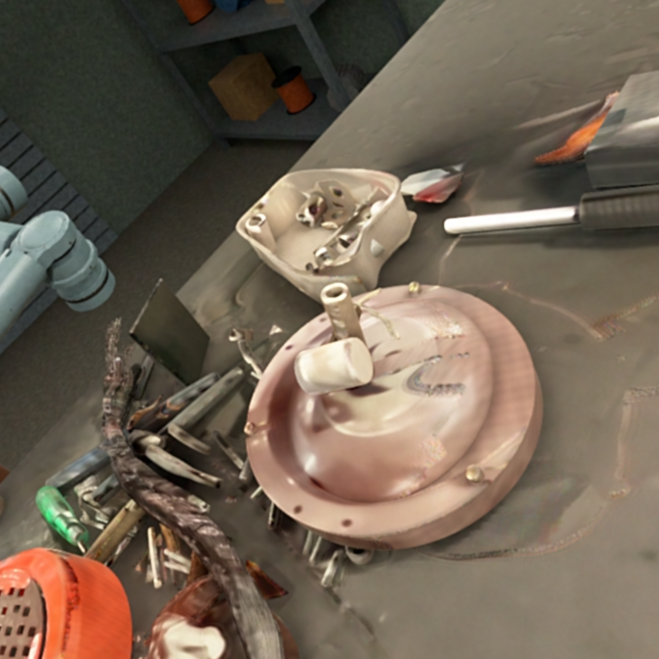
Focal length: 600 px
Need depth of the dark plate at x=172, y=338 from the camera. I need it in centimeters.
~54.9 centimetres
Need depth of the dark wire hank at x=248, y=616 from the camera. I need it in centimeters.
~33.8 centimetres
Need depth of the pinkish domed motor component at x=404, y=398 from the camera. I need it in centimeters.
~36.9 centimetres
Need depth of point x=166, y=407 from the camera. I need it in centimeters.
~54.2 centimetres
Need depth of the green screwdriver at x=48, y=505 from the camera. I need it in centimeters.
~50.8 centimetres
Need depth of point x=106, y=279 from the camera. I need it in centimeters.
~66.9 centimetres
